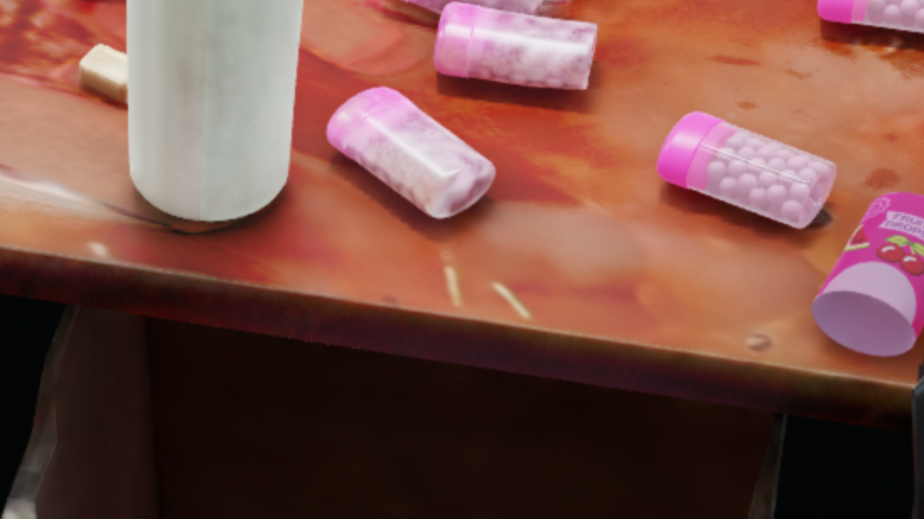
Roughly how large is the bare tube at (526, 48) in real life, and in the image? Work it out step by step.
True size ≈ 6.3 cm
Edges: (436, 36), (591, 58)
Apparent size = √((591 - 436)² + (58 - 36)²) = 157 px
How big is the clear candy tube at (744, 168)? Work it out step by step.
True size ≈ 6.7 cm
Edges: (666, 140), (827, 198)
Apparent size = √((827 - 666)² + (198 - 140)²) = 171 px
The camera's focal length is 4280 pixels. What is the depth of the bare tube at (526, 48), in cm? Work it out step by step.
Depth = focal length · true size / apparent size = 4280 · 6.3 / 157 = 171.7 cm
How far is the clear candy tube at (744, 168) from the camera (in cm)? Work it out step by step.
Depth = focal length · true size / apparent size = 4280 · 6.7 / 171 = 167.7 cm
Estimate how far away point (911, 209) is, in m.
1.630
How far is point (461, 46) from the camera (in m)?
1.719
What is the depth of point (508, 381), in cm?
186.4
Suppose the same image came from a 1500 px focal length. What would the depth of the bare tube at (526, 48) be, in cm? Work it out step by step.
Depth = focal length · true size / apparent size = 1500 · 6.3 / 157 = 60.2 cm
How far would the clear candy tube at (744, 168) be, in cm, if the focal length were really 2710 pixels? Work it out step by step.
Depth = focal length · true size / apparent size = 2710 · 6.7 / 171 = 106.2 cm
